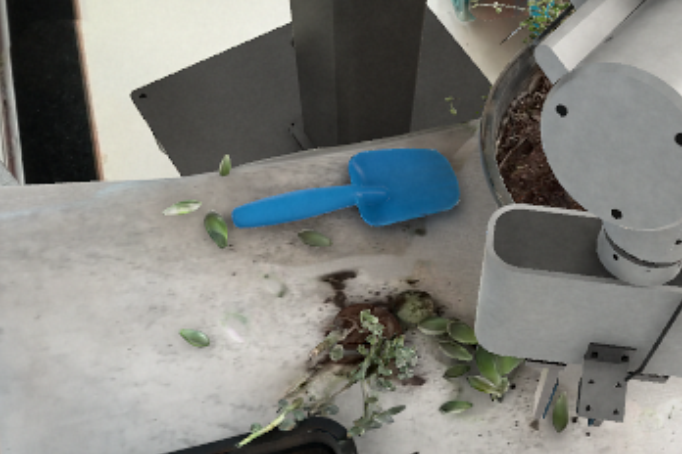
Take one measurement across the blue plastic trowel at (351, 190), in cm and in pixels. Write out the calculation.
Actual span ≈ 18.4 cm
Endpoints: (243, 204), (456, 178)
Span in pixels = sqrt((456 - 243)^2 + (204 - 178)^2) = 215 px
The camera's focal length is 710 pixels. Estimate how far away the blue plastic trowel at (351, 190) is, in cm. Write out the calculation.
Distance from the camera = focal length * actual span / span in pixels = 710 * 18.4 / 215 = 60.8 cm
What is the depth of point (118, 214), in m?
0.585
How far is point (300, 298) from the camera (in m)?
0.579
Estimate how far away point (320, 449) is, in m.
0.505
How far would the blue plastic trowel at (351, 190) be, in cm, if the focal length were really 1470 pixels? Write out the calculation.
Distance from the camera = focal length * actual span / span in pixels = 1470 * 18.4 / 215 = 125.8 cm
